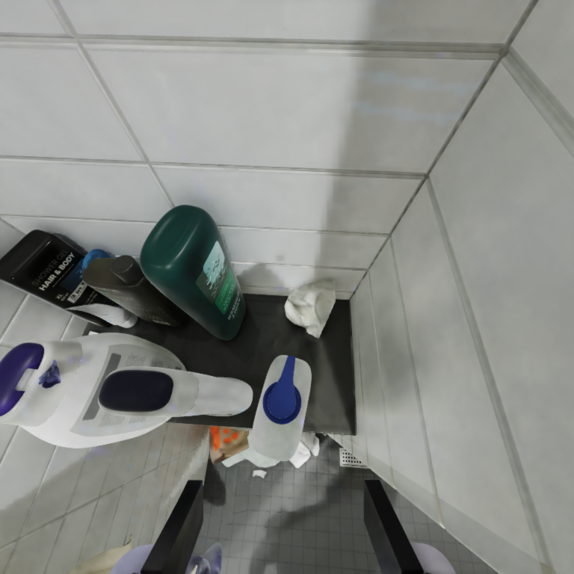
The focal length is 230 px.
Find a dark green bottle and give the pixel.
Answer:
(193, 269)

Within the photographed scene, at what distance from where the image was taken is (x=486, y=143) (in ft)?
0.42

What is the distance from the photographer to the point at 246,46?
126 millimetres

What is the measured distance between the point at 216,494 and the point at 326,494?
0.48 m

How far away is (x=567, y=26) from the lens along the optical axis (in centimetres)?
9.2

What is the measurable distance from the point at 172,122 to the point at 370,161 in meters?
0.15

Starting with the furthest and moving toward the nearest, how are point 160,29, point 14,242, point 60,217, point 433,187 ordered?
point 14,242, point 60,217, point 433,187, point 160,29

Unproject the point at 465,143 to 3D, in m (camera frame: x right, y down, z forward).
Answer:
(0.111, -0.090, 0.146)

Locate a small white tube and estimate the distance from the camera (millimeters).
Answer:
(119, 316), 357 millimeters

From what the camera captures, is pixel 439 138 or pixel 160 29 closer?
pixel 160 29

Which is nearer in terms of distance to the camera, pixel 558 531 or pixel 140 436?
pixel 558 531

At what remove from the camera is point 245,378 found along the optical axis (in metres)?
0.36

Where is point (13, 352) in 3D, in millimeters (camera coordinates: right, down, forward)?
(-178, 43, 152)

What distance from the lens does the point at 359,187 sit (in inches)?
7.92

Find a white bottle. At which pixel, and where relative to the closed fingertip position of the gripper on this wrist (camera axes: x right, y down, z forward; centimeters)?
[219, 398], offset (-5.3, -1.2, 6.5)

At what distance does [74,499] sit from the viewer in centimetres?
39.3

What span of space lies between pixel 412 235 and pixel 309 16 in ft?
0.52

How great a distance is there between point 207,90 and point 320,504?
1.38 m

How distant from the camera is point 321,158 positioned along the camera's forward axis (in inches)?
7.07

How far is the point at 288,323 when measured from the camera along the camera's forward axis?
1.299ft
